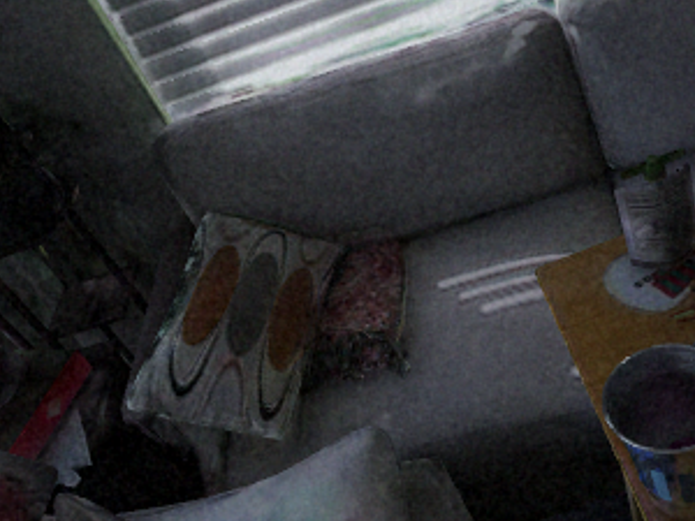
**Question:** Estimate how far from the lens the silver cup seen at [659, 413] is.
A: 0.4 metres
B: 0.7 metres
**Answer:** B

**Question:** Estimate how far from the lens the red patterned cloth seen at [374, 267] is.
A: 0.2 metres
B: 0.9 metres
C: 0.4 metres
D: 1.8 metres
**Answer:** D

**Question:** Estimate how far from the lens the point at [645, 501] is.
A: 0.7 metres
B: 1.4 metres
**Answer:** A

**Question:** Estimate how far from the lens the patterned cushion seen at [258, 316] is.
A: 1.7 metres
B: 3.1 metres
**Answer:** A

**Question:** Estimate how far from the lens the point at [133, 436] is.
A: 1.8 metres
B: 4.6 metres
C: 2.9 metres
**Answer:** A

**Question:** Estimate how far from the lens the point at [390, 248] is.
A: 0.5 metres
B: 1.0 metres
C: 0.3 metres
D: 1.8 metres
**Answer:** D

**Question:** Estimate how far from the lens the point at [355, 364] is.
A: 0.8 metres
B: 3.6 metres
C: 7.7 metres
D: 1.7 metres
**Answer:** D

